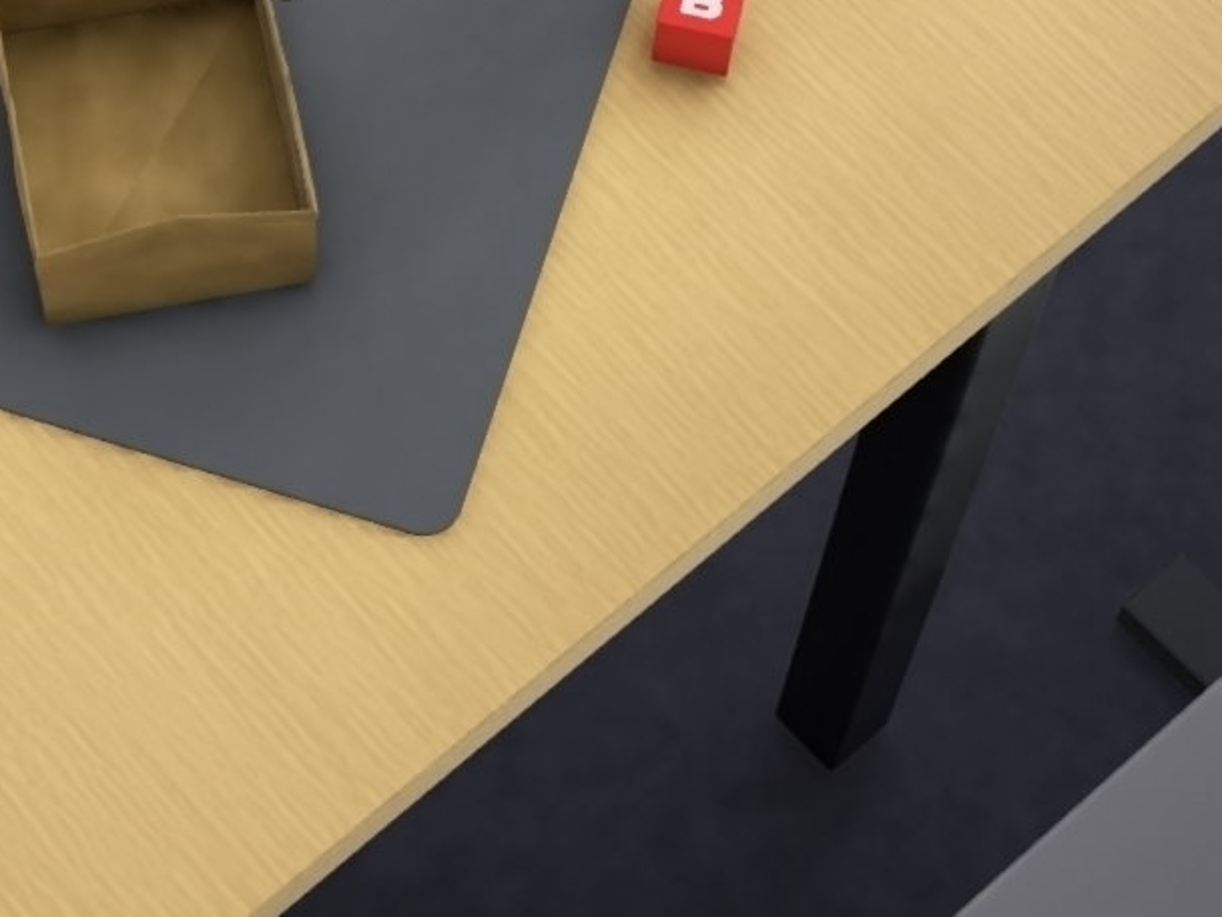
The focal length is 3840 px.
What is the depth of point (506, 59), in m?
1.455
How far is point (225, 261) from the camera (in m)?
1.392
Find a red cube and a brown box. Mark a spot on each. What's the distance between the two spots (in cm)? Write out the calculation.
Red cube: at (705, 3), depth: about 143.2 cm
Brown box: at (155, 167), depth: about 143.5 cm
Difference across the image: about 21.4 cm
Depth difference = 143.5 - 143.2 = 0.3 cm
Distance = sqrt(difference across the image^2 + depth difference^2) = sqrt(21.4^2 + 0.3^2) = 21.4 cm
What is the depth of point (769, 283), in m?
1.409
